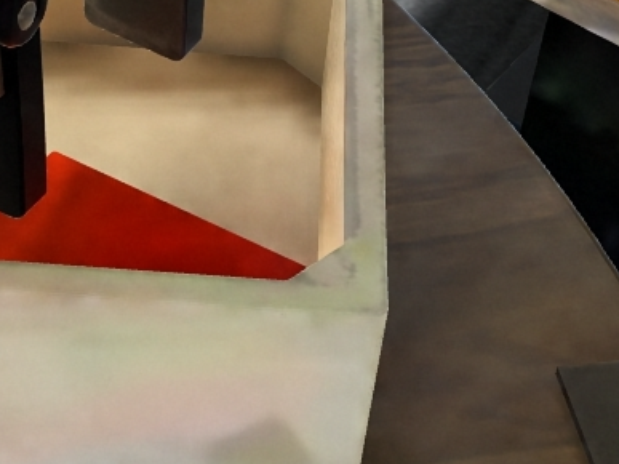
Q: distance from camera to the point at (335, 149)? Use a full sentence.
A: Relative to the camera, the point at (335, 149) sits at a depth of 0.340 metres.
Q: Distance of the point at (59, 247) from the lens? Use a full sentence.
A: The camera sees the point at (59, 247) at a depth of 0.326 metres.
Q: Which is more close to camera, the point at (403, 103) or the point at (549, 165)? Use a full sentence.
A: Checking the point at (403, 103) against the point at (549, 165), the one with less depth is the point at (403, 103).
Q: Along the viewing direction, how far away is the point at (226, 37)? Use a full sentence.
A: From the viewpoint of this photo, the point at (226, 37) is 0.409 metres away.
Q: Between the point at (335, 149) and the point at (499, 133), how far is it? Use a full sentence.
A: The real-world distance between the point at (499, 133) and the point at (335, 149) is approximately 0.082 metres.
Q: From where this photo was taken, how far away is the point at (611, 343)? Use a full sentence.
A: The camera sees the point at (611, 343) at a depth of 0.370 metres.
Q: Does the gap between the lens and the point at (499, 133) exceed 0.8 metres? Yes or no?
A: no
